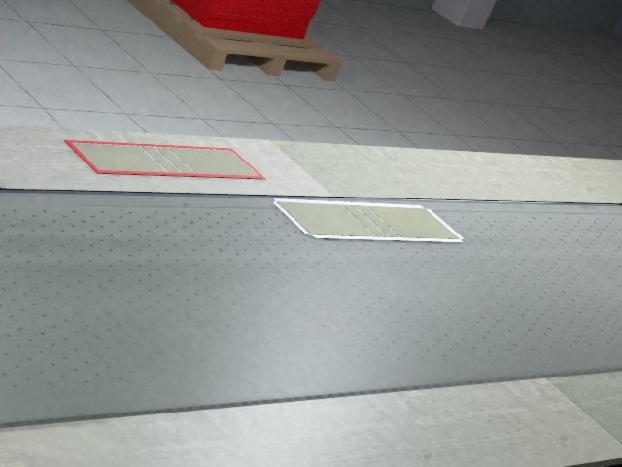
What's the distance from my viewpoint to the point at (186, 280)? Tell me briefly. -> Somewhere near 3.78 m.
Compute the depth of the grey cover at (349, 223) in camera coordinates. Tell me briefly. -> Looks like 4.43 m.
Where along the depth axis is the grey perforated conveyor belt at (176, 304), counting from the camera? Tell me briefly. -> Close to 3.66 m.
what depth is the point at (570, 458) at
Tell me briefly. -> 3.74 m, roughly.
What's the range from the camera to the point at (420, 294)? Tell me briefly. -> Approximately 4.22 m.
How far does the camera sit from the point at (13, 134)? Tell me briefly. -> Somewhere near 4.10 m.
